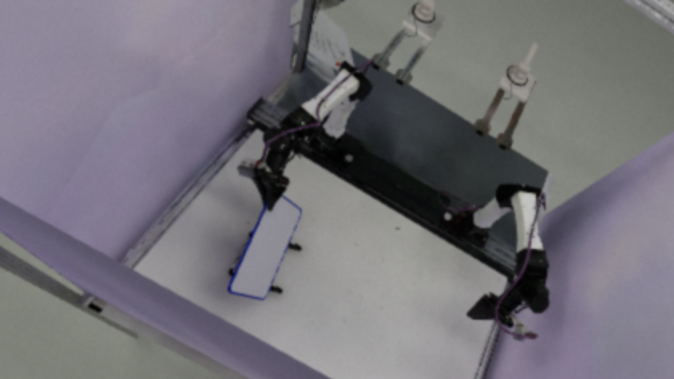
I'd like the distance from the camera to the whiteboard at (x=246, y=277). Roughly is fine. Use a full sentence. The picture puts the whiteboard at (x=246, y=277) at a depth of 1.3 m.
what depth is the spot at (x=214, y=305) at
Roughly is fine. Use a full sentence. The range from the camera to the spot at (x=214, y=305) is 1.5 m.
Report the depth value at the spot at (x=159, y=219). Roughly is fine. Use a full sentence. The spot at (x=159, y=219) sits 1.6 m from the camera.
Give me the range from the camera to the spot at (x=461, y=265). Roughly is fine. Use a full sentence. The spot at (x=461, y=265) appears at a camera distance of 1.6 m.
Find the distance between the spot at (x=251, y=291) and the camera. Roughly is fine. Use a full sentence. The distance between the lens and the spot at (x=251, y=291) is 1.4 m.
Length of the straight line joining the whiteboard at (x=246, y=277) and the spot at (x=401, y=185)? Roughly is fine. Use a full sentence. A straight line from the whiteboard at (x=246, y=277) to the spot at (x=401, y=185) would be 0.7 m long.
